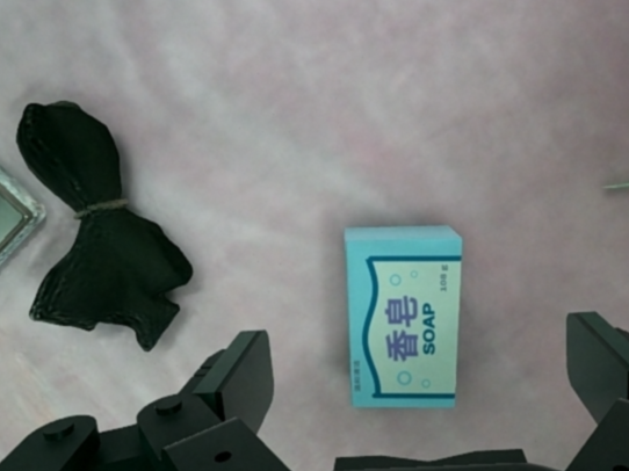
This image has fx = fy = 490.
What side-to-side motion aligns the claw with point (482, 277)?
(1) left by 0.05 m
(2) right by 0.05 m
(2)
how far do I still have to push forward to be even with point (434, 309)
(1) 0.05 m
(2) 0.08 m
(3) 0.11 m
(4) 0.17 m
(3)
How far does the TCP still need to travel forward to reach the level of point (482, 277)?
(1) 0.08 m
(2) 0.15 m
(2)
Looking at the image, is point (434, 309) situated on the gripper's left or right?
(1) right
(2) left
(1)
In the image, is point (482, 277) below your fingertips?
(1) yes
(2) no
(2)
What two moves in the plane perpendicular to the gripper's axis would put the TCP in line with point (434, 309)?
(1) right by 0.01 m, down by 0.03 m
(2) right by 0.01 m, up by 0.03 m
(1)
